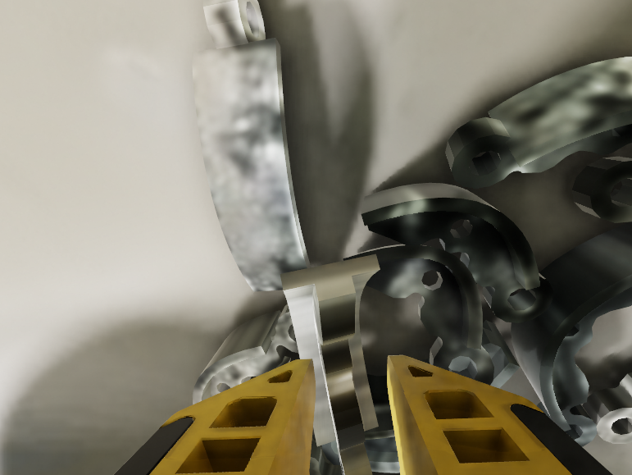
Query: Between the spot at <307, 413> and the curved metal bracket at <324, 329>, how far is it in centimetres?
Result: 2.9 centimeters
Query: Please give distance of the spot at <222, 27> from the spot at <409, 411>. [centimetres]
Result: 9.6 centimeters
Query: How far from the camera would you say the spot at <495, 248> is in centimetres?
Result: 8.0 centimeters
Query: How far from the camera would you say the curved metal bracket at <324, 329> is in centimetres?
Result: 6.9 centimeters
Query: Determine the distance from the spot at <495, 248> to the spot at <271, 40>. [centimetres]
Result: 7.9 centimeters
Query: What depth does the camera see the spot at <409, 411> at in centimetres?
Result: 6.1 centimeters
